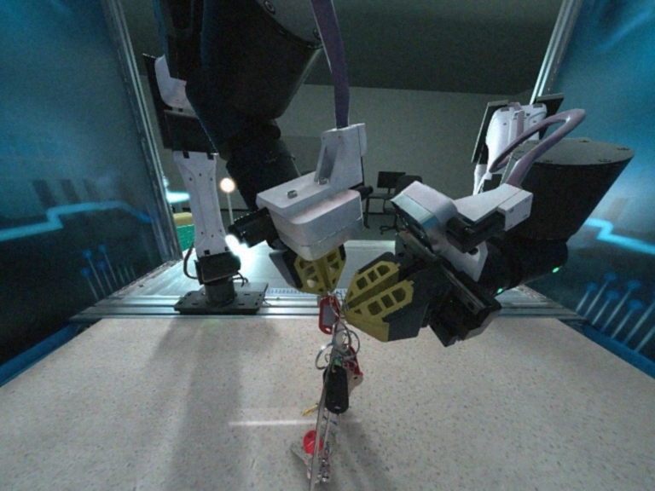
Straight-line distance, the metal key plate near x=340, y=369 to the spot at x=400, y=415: 21 centimeters.
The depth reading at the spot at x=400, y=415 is 28 centimeters.
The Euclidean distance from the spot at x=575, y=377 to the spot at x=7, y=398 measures 92 centimeters.
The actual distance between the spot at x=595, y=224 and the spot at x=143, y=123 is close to 127 centimeters.
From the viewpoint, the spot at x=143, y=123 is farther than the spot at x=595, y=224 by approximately 9 centimeters.
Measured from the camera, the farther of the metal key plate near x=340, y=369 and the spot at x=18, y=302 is the spot at x=18, y=302.
